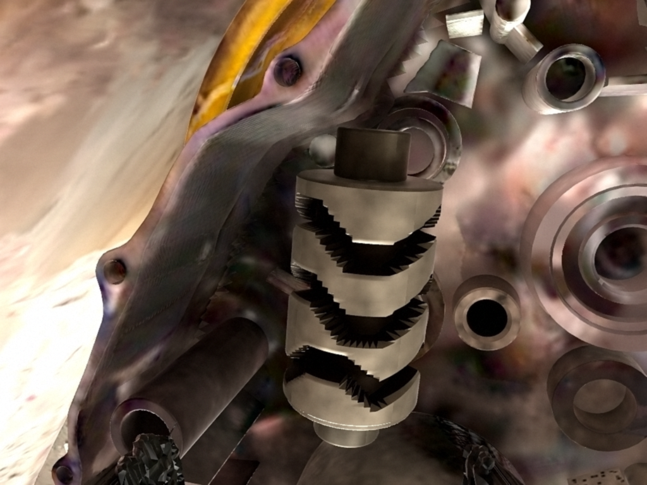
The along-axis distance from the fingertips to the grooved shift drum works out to 38 millimetres.
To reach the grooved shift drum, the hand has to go right.
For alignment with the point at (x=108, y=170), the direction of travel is left.
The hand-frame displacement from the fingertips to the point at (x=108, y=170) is 149 millimetres left, 21 millimetres down and 273 millimetres forward.
